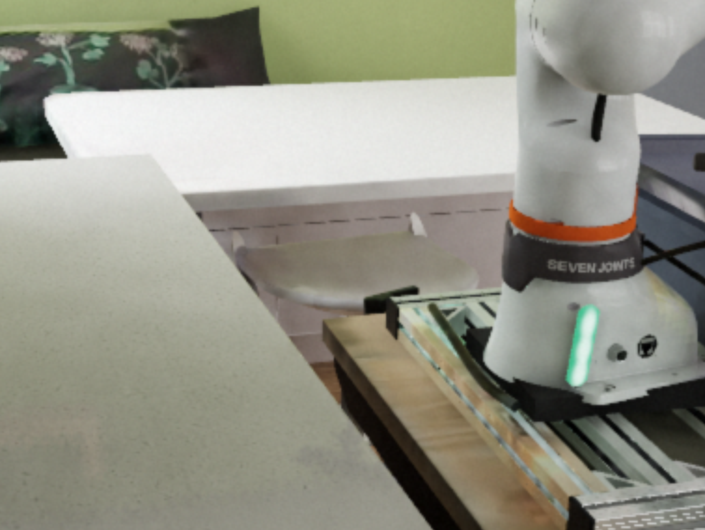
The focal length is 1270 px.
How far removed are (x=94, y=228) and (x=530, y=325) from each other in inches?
16.89

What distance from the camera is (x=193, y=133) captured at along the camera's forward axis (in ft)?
7.608

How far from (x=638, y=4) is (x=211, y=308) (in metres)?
0.417

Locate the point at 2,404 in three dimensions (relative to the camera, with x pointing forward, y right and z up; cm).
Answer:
(87.1, -24.3, -9.6)

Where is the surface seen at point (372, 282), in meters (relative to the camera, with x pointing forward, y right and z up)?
(2.192, 0.033, -0.031)

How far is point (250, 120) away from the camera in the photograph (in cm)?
243.0

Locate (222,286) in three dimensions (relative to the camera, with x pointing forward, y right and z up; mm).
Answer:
(1101, -112, -19)

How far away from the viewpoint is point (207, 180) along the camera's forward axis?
203.9cm

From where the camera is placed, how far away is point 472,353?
1299 millimetres

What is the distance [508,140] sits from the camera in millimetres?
2356

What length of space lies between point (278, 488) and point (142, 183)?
66.9cm

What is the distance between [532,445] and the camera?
1.126 meters

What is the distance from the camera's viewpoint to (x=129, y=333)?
99.7 centimetres

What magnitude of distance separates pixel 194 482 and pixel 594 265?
50.8 cm

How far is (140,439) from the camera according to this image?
832mm

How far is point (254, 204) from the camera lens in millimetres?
2016

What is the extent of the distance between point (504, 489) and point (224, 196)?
0.978 metres

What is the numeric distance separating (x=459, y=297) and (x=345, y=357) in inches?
6.14
